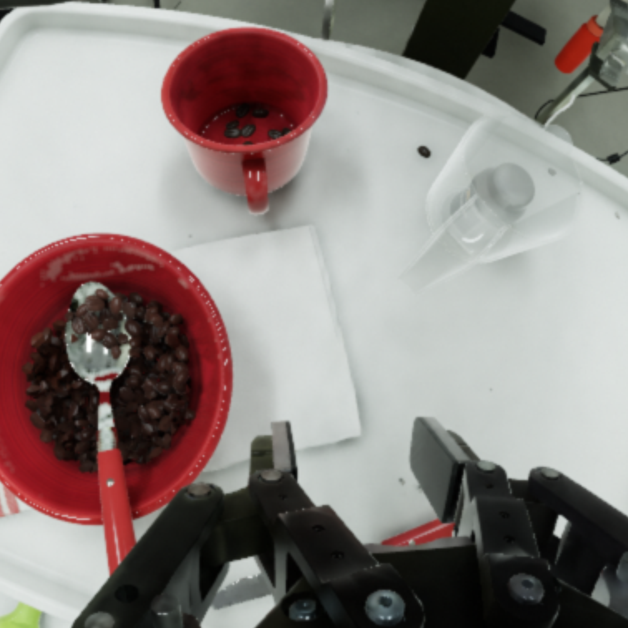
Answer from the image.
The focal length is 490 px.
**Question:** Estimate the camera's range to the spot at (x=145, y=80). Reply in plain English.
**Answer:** Estimated at 33.5 centimeters.

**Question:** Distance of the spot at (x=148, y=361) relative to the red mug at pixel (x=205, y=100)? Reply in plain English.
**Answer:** I'd say 18.1 centimeters.

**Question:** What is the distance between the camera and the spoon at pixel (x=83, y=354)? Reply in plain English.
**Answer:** That's 27.7 centimeters.

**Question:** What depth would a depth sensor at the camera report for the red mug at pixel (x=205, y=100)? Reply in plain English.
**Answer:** 30.8 centimeters, roughly.

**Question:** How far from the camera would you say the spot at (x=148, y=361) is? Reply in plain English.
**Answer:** The depth is 29.3 centimeters.

